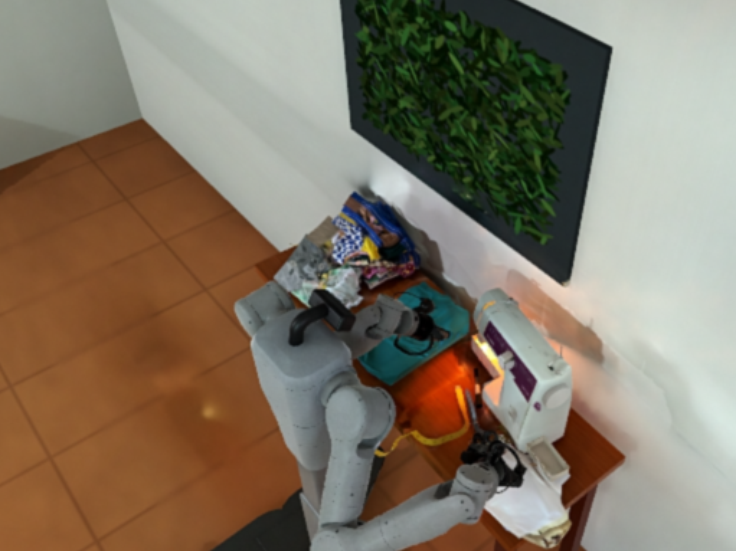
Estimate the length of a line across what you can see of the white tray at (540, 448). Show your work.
Real span: about 12.3 cm
Edges: (533, 440), (560, 476)
Span in the image = sqrt((560 - 533)^2 + (476 - 440)^2) = 45 px
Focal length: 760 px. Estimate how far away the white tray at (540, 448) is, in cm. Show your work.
Depth = focal length * real span / span in the image = 760 * 12.3 / 45 = 207.7 cm
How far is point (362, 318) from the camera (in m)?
1.95
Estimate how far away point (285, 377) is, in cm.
161.7
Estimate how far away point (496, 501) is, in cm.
190.3
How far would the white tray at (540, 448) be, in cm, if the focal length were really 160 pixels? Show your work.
Depth = focal length * real span / span in the image = 160 * 12.3 / 45 = 43.7 cm
